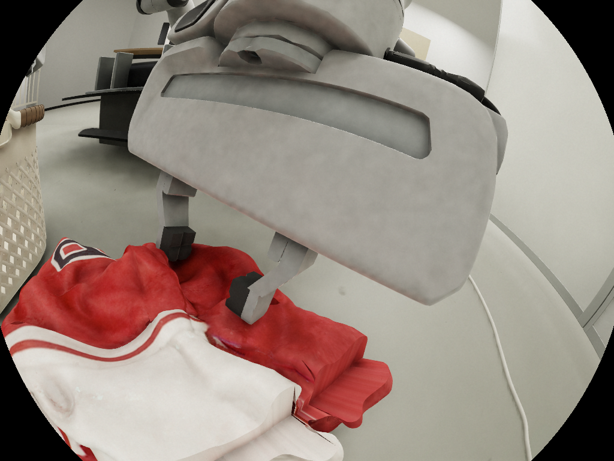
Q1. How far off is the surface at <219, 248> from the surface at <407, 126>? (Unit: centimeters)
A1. About 11.5 cm.

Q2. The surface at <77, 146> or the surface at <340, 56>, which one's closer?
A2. The surface at <340, 56>.

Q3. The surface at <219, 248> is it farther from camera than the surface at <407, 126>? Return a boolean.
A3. True

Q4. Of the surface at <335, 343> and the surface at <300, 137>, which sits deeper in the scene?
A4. The surface at <335, 343>.

